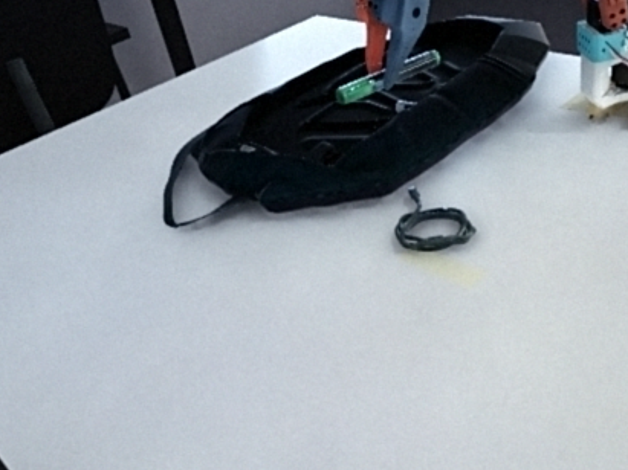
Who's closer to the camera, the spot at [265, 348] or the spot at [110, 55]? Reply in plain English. the spot at [265, 348]
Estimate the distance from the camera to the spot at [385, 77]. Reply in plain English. Maybe 0.736 m.
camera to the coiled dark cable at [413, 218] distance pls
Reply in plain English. I'd say 0.679 m.
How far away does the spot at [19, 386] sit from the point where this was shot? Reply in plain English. 0.604 m or so.
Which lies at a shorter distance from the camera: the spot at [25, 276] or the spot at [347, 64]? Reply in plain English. The spot at [25, 276] is nearer the lens.
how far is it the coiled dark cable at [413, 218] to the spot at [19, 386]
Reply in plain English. About 0.386 m.
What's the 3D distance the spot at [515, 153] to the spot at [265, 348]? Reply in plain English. Just about 0.372 m.
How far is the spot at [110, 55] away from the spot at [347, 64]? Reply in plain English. About 0.829 m.
